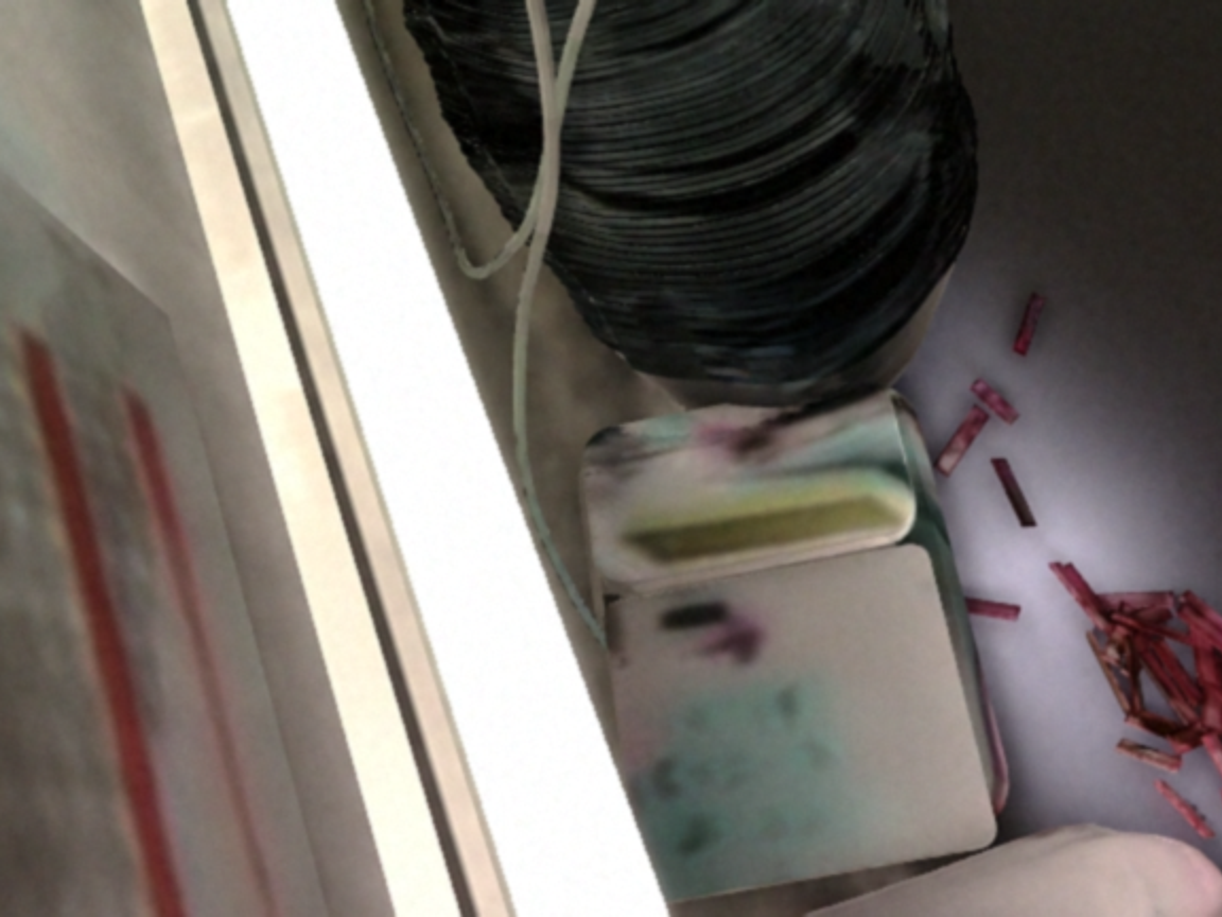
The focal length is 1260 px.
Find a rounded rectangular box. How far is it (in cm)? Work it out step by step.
Position in the image: (843, 580)
Endpoints: (748, 405), (830, 874)
Size in pixels = √((830 - 748)² + (874 - 405)²) = 476 px
Real size ≈ 15.9 cm
Depth = focal length · real size / size in pixels = 1260 · 15.9 / 476 = 42.1 cm
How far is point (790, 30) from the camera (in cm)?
46.6
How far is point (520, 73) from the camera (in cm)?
47.6
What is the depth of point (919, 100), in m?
0.442
